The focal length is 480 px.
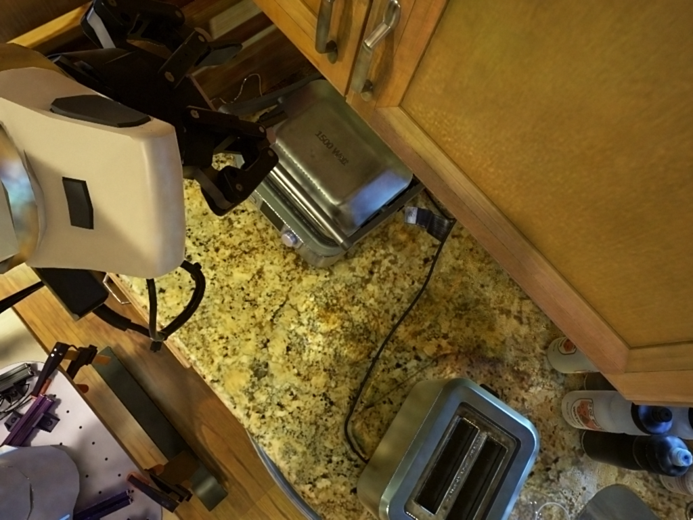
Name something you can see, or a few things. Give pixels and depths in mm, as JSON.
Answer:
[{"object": "white bottle", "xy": [591, 405], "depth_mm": 889}, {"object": "silver toaster", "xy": [432, 457], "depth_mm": 740}]

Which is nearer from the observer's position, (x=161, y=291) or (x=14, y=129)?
(x=14, y=129)

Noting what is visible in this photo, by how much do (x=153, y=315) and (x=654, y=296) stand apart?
0.364 m

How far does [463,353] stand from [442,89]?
2.268ft

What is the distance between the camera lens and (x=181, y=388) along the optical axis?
1.708m

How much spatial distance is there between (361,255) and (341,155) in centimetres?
22.4

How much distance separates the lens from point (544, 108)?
33.7 cm

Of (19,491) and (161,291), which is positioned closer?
(19,491)

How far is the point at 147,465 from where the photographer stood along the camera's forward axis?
1628mm

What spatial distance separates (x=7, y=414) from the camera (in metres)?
0.854

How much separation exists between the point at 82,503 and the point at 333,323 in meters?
0.547

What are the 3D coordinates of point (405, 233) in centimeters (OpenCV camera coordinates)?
(12.7, -5.8, 103.4)

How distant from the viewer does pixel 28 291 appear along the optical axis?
0.370 metres

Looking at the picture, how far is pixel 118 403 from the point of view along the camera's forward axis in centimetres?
166.3

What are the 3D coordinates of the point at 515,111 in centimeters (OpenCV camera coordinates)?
(12.7, -11.2, 35.9)

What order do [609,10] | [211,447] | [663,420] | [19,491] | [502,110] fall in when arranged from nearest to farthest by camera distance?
[609,10] < [502,110] < [19,491] < [663,420] < [211,447]

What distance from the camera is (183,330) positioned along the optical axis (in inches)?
35.72

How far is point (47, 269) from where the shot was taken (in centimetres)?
26.5
